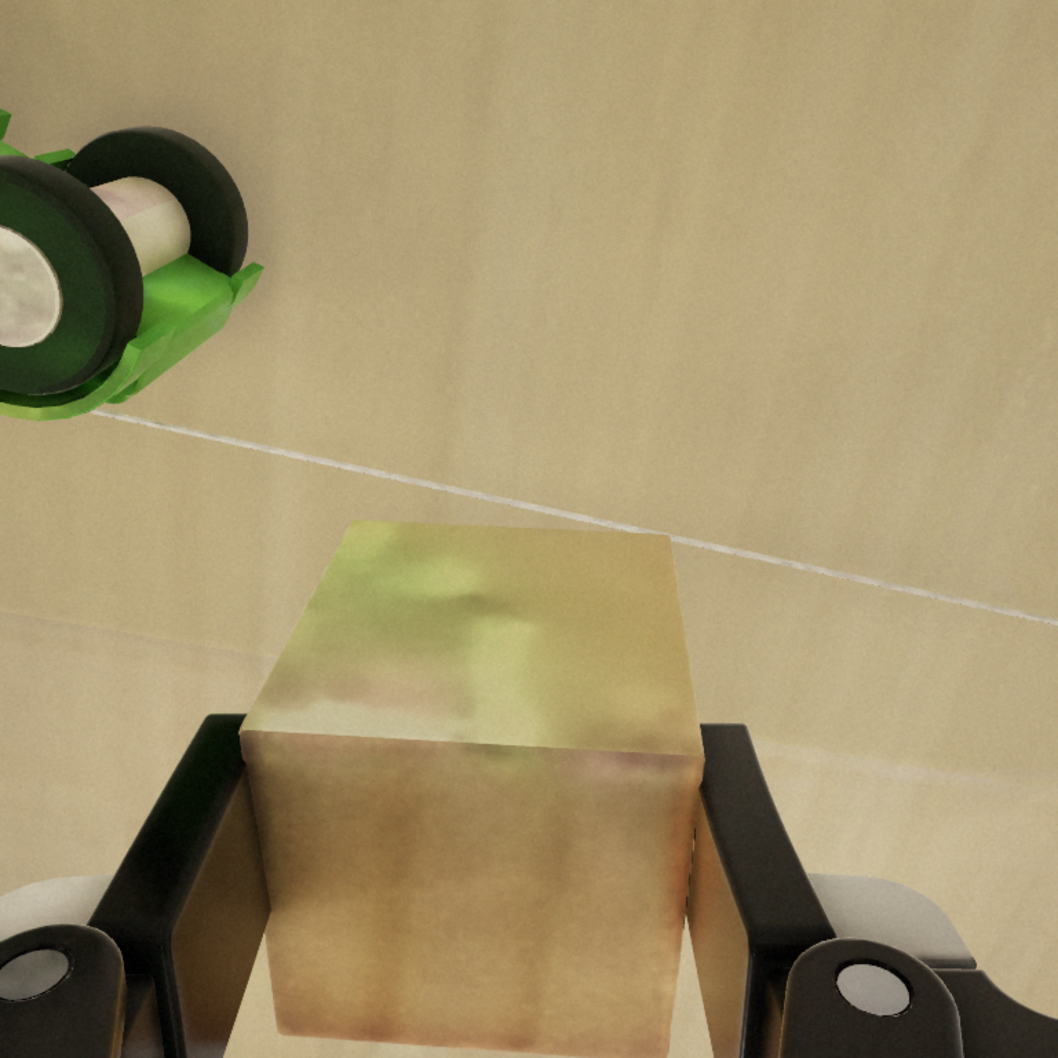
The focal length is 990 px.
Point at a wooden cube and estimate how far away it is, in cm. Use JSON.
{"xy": [525, 856], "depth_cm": 10.5}
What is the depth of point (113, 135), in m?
0.15
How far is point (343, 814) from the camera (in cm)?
10.4
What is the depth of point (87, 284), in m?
0.12
